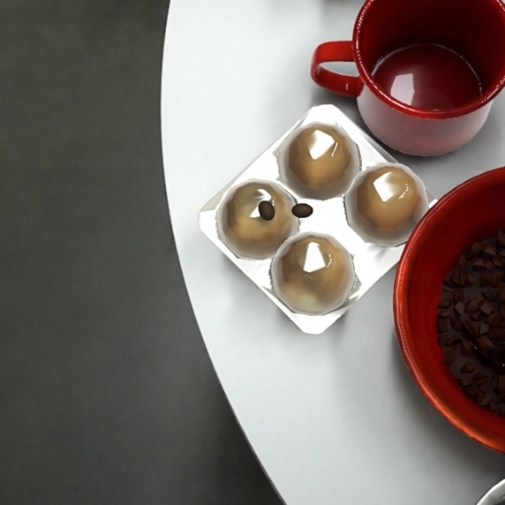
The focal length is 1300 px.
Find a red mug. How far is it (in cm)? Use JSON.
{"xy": [443, 20], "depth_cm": 78.2}
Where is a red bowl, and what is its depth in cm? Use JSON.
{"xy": [416, 287], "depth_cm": 71.2}
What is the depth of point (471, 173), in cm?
77.6
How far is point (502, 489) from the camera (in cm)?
64.3
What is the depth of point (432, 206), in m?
0.716
